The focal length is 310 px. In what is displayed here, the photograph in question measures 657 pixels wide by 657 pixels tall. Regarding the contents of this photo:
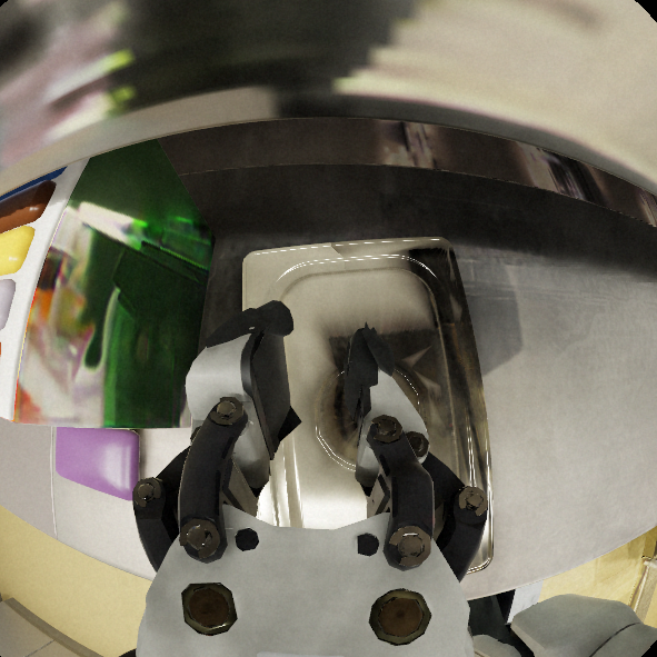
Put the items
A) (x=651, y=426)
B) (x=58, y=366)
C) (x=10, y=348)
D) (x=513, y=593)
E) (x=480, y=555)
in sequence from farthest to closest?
(x=513, y=593) > (x=651, y=426) > (x=480, y=555) > (x=58, y=366) > (x=10, y=348)

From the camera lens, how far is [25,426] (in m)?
0.213

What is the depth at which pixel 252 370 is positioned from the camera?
0.087m

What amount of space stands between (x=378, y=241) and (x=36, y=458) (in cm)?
39.8

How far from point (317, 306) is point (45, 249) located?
0.556ft

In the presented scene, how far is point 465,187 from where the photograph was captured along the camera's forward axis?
0.277m

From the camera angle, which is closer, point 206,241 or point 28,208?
point 28,208

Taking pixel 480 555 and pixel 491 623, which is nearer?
pixel 480 555

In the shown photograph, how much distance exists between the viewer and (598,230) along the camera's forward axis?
0.266 metres

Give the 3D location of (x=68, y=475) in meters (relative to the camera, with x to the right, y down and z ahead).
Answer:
(-0.221, 0.125, 0.182)

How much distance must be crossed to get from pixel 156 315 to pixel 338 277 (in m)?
0.127

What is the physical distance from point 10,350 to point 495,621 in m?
1.035

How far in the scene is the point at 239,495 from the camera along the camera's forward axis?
0.074m

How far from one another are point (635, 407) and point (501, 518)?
19.5 cm

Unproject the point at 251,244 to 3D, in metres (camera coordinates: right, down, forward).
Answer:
(-0.066, -0.073, 0.260)

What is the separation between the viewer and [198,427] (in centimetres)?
8.5

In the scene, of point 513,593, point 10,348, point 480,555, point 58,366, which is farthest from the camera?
point 513,593

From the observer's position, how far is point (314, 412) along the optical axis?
0.198m

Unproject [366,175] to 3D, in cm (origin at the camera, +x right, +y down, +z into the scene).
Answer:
(3.7, -14.9, 28.0)

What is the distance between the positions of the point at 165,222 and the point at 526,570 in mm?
388

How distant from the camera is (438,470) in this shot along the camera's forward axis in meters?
0.082

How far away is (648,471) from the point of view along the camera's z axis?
0.614 ft

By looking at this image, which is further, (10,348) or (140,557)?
(140,557)
